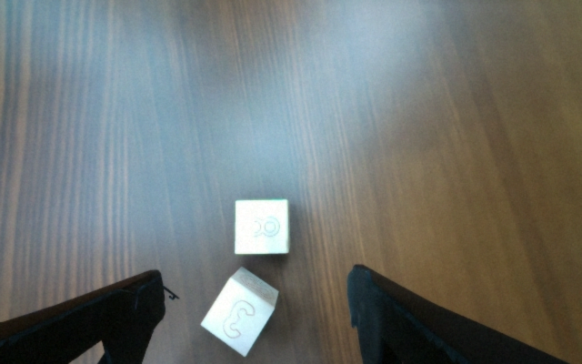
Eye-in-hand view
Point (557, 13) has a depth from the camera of 0.177 meters.
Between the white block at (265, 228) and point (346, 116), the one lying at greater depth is point (346, 116).
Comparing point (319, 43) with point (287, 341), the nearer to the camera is point (287, 341).
